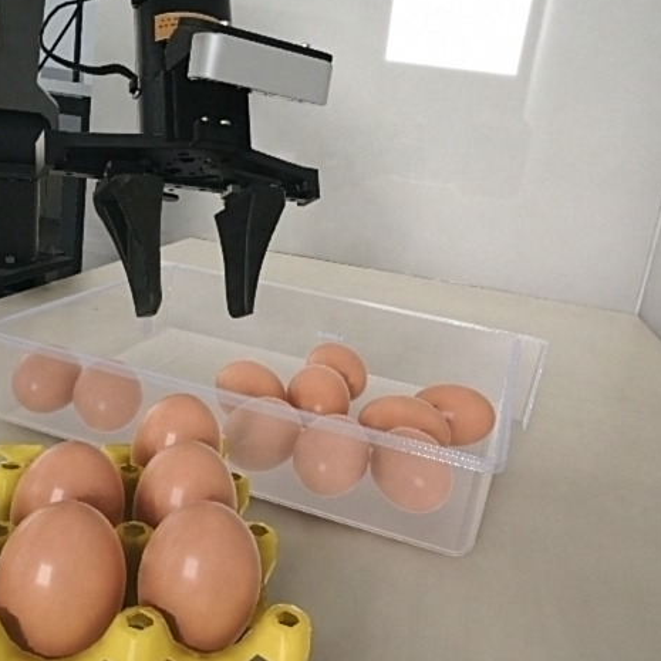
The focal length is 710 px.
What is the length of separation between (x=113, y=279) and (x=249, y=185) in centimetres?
48.3

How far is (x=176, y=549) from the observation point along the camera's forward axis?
0.761ft

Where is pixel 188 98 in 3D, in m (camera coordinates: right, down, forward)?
(-0.075, -0.122, 0.368)

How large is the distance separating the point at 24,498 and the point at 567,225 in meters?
0.931

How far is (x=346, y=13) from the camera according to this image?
40.45 inches

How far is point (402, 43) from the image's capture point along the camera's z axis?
1.023 meters

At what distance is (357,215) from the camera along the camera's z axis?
109.7 cm

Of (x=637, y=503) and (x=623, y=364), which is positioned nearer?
(x=637, y=503)

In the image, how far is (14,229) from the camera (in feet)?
2.292

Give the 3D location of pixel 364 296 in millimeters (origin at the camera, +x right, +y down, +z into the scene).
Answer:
(44, -45, 927)

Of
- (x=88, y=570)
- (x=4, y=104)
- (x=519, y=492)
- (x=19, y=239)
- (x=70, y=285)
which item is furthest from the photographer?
(x=70, y=285)

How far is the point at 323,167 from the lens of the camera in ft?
3.573

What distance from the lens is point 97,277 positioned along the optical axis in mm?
823

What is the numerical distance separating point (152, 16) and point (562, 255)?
2.637 ft

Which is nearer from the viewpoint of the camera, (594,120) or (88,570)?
(88,570)

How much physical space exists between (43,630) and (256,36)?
26.4cm

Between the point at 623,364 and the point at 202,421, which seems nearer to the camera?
the point at 202,421

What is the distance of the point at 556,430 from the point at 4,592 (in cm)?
45.0

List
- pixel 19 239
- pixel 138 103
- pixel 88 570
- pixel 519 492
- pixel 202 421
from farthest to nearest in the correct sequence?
pixel 19 239
pixel 519 492
pixel 138 103
pixel 202 421
pixel 88 570

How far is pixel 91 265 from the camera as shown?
47.49 inches

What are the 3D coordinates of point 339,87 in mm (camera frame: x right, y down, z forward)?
(13, -365, 1055)

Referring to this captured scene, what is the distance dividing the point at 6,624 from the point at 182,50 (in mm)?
273

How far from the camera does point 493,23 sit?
0.994 m
